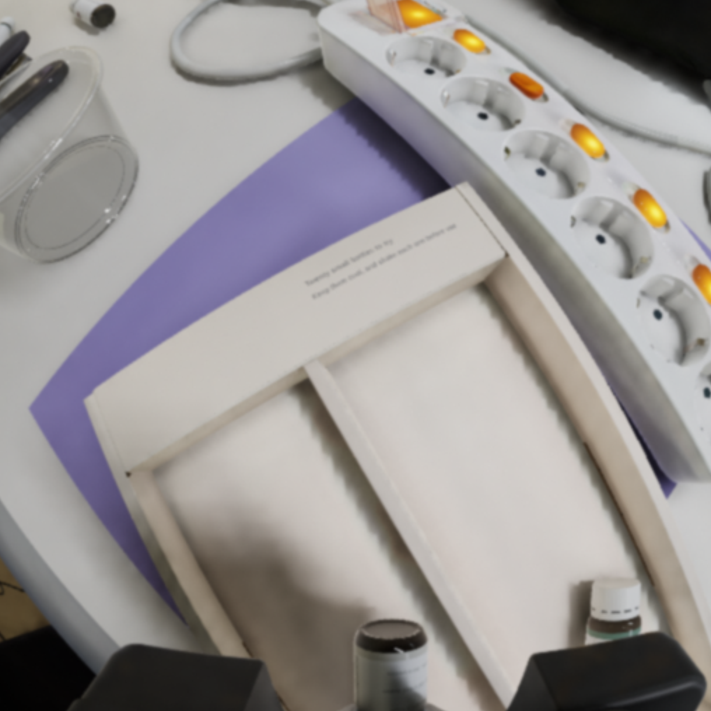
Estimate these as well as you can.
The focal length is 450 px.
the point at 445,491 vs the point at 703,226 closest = the point at 445,491
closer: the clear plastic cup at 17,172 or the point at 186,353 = the point at 186,353
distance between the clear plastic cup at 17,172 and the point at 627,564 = 15.9 in
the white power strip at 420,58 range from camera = 8.4 in
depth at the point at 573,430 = 7.0 in
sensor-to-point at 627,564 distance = 6.3 in
